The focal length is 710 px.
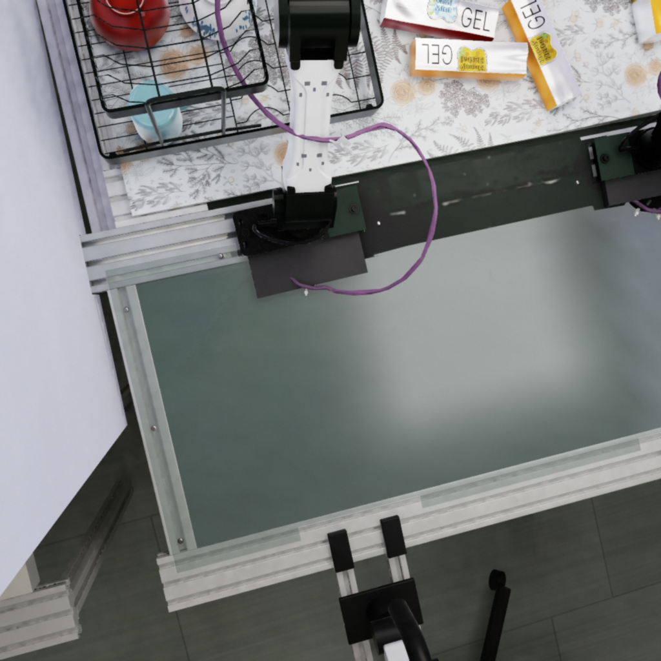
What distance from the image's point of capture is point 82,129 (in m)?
1.125

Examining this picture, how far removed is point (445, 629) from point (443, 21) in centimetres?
160.1

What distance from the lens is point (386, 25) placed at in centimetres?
113.2

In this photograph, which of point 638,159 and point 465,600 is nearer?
point 638,159

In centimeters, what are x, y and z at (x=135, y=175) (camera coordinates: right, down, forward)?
(-29.8, -23.8, 109.6)

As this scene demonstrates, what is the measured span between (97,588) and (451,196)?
1382mm

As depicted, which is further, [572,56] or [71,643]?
[71,643]

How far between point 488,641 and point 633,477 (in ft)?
2.886

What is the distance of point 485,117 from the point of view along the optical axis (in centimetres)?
117.5

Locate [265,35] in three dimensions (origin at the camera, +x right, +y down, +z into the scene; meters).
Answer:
(-0.101, -0.461, 1.116)

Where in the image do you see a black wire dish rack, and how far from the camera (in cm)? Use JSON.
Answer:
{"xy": [173, 100], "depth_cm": 85.5}

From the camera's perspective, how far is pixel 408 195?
116.6 centimetres

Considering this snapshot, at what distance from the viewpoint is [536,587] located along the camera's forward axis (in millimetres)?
2043

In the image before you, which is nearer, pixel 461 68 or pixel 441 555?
pixel 461 68

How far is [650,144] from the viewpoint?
1.148 metres

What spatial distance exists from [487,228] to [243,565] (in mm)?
681

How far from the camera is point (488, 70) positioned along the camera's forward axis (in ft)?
3.717

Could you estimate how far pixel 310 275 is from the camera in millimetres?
1130
